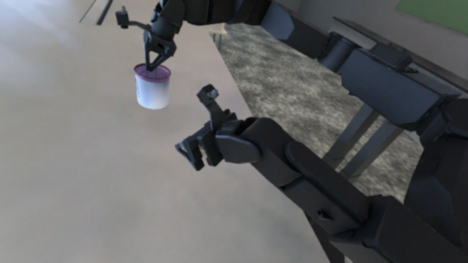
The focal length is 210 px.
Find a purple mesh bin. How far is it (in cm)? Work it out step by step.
Location: (145, 85)
Edge pixels: (136, 85), (169, 87)
Size in pixels = sqrt((169 - 136)**2 + (87 - 85)**2) = 33 px
Real size ~ 8.3 cm
Distance from the camera = focal length * real size / size in pixels = 210 * 8.3 / 33 = 52.8 cm
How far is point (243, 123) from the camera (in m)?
0.37
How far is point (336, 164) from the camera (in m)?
0.94
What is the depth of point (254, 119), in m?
0.39
